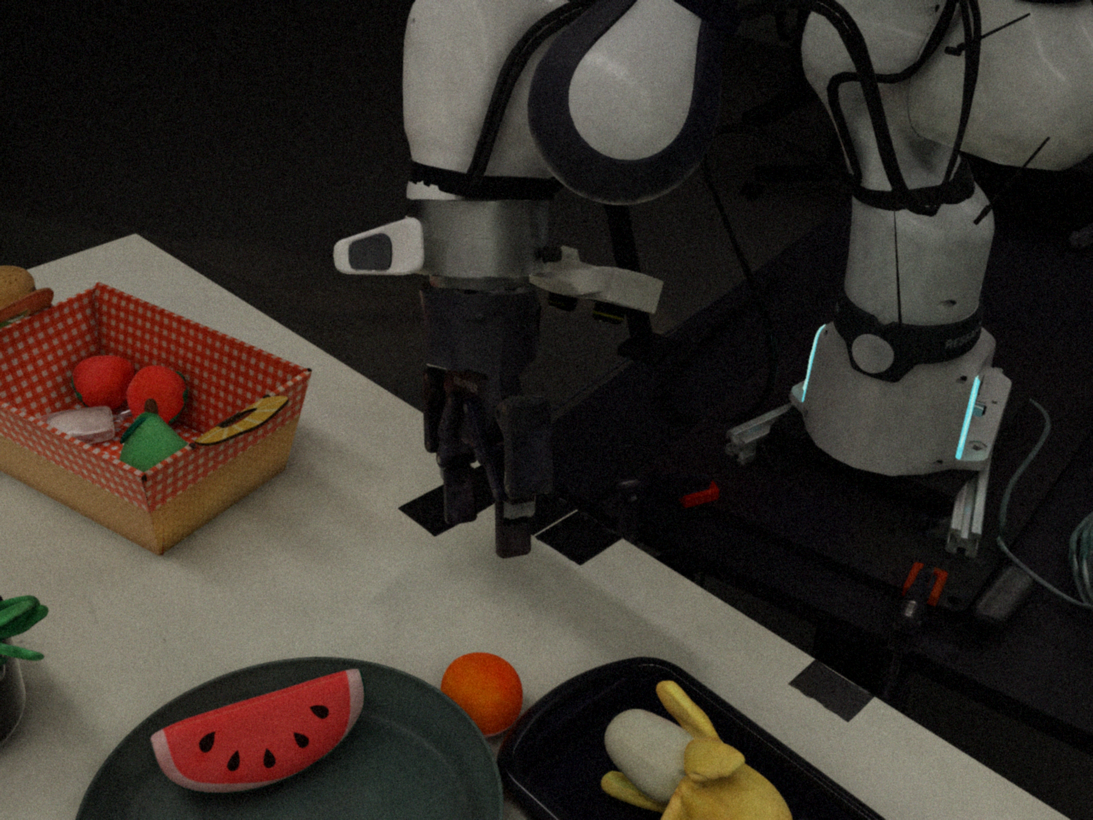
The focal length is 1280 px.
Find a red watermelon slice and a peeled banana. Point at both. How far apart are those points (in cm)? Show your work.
Red watermelon slice: at (225, 752), depth ≈ 77.1 cm
Peeled banana: at (667, 773), depth ≈ 76.0 cm
Offset across the image ≈ 26.6 cm
Depth offset = 77.1 - 76.0 = 1.1 cm
Distance = √(offset across the image² + depth offset²) = √(26.6² + 1.1²) = 26.6 cm
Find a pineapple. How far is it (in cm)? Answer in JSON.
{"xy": [10, 624], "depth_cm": 78.5}
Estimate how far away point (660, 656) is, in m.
0.915
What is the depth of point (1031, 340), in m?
1.349
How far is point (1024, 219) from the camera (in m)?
1.596
